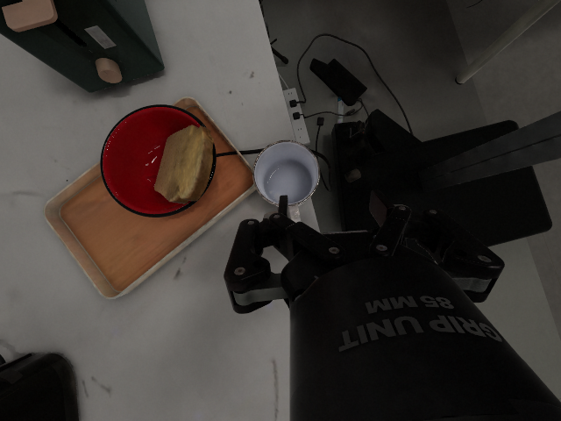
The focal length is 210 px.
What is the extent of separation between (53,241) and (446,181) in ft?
3.031

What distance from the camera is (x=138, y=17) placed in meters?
0.328

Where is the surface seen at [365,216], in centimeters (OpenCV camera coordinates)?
(31.3, 2.0, 74.0)

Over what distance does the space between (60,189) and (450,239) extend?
0.539 m

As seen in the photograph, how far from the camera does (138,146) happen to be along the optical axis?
338mm

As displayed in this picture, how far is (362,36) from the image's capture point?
0.908m

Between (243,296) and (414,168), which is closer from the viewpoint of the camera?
(243,296)

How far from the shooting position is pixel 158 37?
1.265 feet

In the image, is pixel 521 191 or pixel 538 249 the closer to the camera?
pixel 521 191

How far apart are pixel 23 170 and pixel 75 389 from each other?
1.205 feet

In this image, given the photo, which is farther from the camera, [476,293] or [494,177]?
[494,177]

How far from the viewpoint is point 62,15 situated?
26.1 cm

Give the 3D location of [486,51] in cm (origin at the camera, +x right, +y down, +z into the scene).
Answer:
(75.6, -58.1, 71.4)

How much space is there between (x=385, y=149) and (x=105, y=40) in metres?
0.778

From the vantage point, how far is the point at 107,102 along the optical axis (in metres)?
0.383

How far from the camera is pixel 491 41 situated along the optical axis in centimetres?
86.3

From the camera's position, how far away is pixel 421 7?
2.945ft
